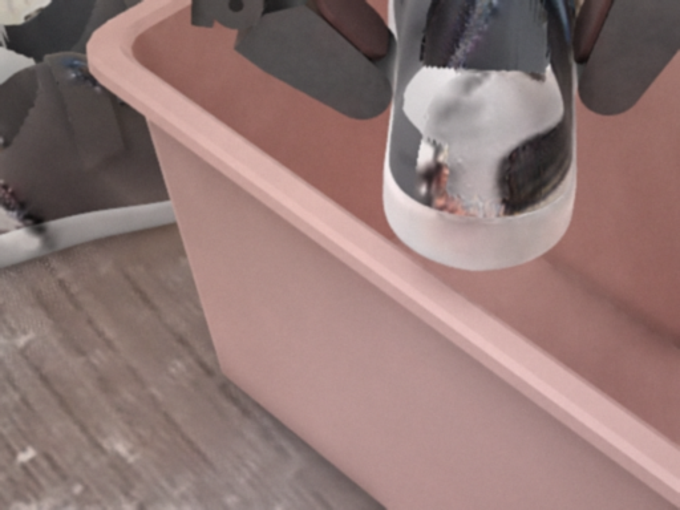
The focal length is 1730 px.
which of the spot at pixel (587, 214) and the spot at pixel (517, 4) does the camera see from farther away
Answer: the spot at pixel (587, 214)
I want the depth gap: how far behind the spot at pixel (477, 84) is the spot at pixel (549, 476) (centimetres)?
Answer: approx. 10 cm
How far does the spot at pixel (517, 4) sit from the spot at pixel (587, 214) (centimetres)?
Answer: approx. 26 cm
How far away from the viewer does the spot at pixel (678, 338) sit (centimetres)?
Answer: approx. 79 cm
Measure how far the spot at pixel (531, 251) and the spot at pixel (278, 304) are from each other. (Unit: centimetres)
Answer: approx. 18 cm
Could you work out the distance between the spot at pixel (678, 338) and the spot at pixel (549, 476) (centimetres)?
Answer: approx. 22 cm
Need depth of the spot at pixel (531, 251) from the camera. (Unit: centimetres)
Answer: approx. 54 cm
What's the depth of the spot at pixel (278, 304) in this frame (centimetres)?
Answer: approx. 70 cm
